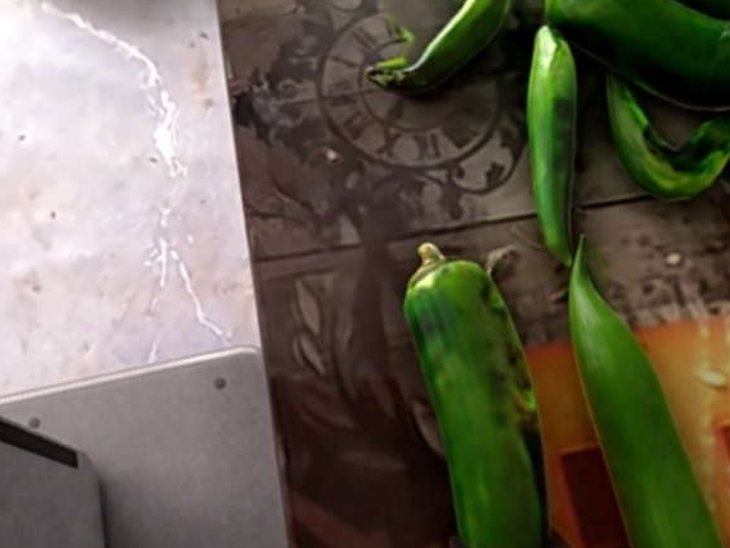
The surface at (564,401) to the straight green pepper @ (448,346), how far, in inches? 2.1 in
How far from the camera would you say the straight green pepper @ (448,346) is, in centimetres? 19.7 cm
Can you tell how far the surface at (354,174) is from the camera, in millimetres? 256 mm
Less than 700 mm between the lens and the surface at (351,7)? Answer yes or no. Yes
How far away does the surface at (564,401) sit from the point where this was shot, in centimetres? 22.3 cm
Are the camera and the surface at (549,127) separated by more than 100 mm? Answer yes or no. Yes
